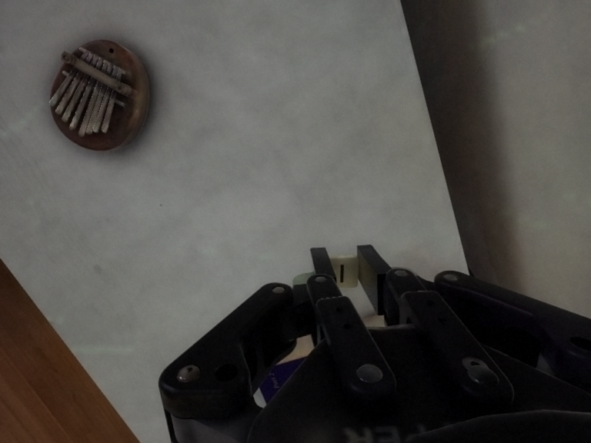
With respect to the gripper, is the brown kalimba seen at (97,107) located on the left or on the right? Left.
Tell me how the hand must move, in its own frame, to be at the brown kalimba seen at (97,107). Left: 149 millimeters, up: 88 millimeters, forward: 48 millimeters.
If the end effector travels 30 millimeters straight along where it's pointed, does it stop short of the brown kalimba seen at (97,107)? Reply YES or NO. YES.
